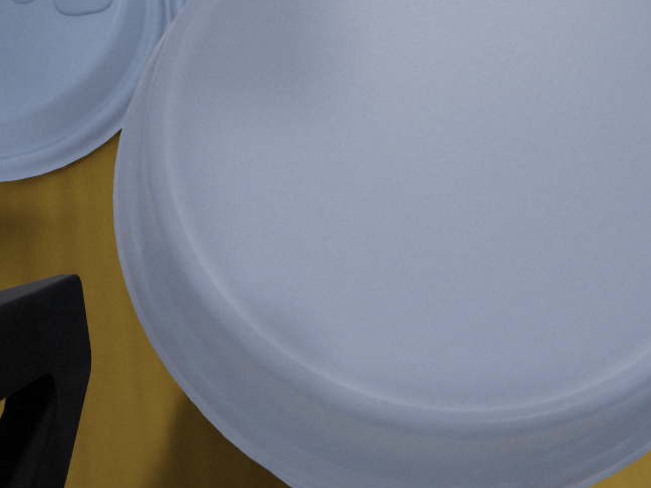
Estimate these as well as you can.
Q: How far back from the lens is the surface at [137, 279]? Report lengths in mm. Leave out the unit.
A: 108
Q: how far is it the surface at [596, 215] to the surface at [137, 279]
Report lengths in mm. Leave out the unit.
A: 54
Q: the surface at [174, 206] further than 50 mm from cam
A: Yes
Q: Give me the depth of the surface at [596, 215]. Report lengths in mm. Leave out the unit.
A: 98
Q: Looking at this photo, is the surface at [14, 169] or the surface at [339, 212] farther from where the picture was taken?
A: surface at [14, 169]
Q: I'd like the distance from the camera to the surface at [319, 53]. Report lengths in mm. Leave out the unit.
A: 104
